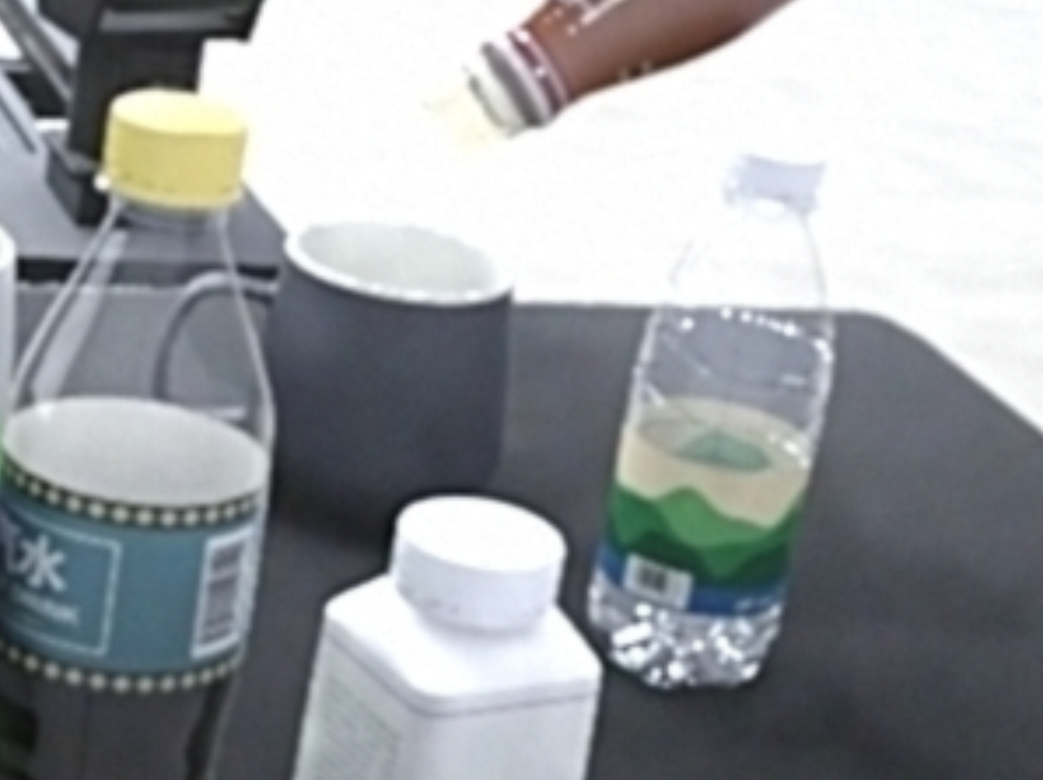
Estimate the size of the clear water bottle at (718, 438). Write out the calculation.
Real span ≈ 17.9 cm
Edges: (670, 684), (780, 133)
Span in the image = √((780 - 670)² + (684 - 133)²) = 562 px
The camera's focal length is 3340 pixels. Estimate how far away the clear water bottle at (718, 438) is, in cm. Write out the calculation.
Depth = focal length × real span / span in the image = 3340 × 17.9 / 562 = 106.4 cm
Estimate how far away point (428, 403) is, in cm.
112.5
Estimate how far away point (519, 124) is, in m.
1.129
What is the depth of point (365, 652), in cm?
84.2
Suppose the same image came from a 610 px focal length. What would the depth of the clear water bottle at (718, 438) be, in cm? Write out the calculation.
Depth = focal length × real span / span in the image = 610 × 17.9 / 562 = 19.4 cm
